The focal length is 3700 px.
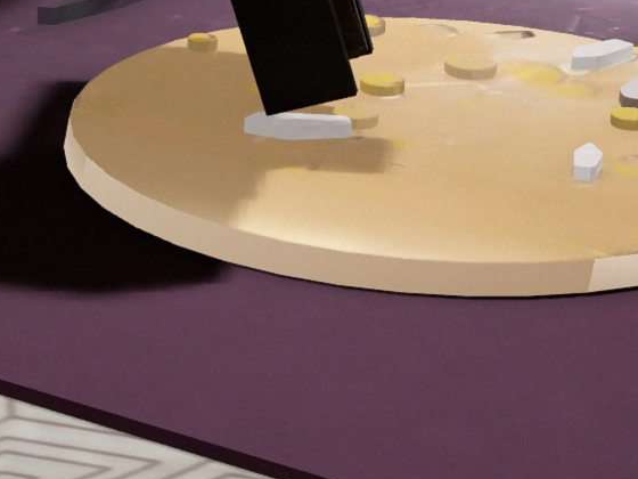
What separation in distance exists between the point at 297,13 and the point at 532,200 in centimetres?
8.3

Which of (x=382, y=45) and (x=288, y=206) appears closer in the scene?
(x=288, y=206)

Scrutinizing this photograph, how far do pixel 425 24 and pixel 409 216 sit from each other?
0.170m

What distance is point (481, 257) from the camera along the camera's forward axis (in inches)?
37.73

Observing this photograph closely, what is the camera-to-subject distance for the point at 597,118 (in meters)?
1.067

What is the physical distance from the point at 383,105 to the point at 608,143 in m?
0.068

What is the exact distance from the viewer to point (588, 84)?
3.591ft

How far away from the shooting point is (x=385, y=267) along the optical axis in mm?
958

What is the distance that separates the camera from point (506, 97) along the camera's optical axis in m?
1.080

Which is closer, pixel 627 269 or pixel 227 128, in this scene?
pixel 627 269

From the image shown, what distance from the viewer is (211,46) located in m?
1.108

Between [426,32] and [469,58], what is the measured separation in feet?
0.121

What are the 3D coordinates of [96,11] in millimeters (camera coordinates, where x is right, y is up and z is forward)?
(-70, 72, 1170)

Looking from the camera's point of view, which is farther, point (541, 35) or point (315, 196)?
point (541, 35)

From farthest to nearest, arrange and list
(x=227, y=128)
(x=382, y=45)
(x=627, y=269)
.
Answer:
1. (x=382, y=45)
2. (x=227, y=128)
3. (x=627, y=269)

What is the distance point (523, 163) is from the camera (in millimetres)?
1027

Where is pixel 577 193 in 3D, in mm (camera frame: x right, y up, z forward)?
(70, 13, 1007)

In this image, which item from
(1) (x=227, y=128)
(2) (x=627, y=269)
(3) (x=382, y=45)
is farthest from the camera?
(3) (x=382, y=45)

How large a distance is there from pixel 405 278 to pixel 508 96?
138 millimetres

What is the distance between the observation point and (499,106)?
1.072 metres

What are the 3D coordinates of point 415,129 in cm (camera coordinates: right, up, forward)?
(2.7, 3.1, 105.0)

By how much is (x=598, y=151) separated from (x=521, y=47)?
10.5 centimetres

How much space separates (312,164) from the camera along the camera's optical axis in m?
1.019
